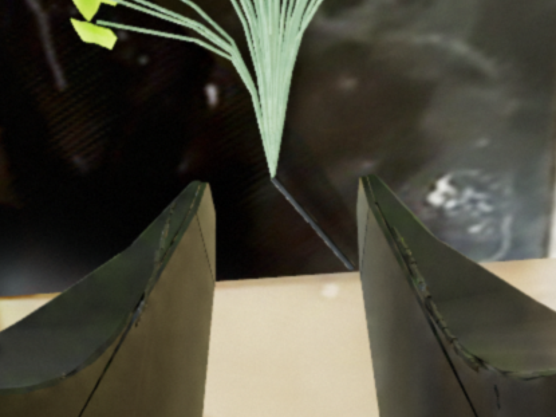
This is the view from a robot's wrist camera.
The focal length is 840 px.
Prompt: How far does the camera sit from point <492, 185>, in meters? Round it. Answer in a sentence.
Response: Relative to the camera, point <492, 185> sits at a depth of 0.19m.

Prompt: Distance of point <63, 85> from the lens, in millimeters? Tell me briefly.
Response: In this image, the depth of point <63, 85> is roughly 182mm.

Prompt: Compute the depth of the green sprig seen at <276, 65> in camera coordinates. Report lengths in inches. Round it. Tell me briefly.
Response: The green sprig seen at <276, 65> sits 7in from the camera.

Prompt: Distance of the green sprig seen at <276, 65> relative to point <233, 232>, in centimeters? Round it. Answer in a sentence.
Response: The real-world distance between point <233, 232> and the green sprig seen at <276, 65> is approximately 4cm.

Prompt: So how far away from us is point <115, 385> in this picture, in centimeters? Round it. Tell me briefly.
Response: The depth of point <115, 385> is 8cm.

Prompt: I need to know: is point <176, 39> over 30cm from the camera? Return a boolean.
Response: False

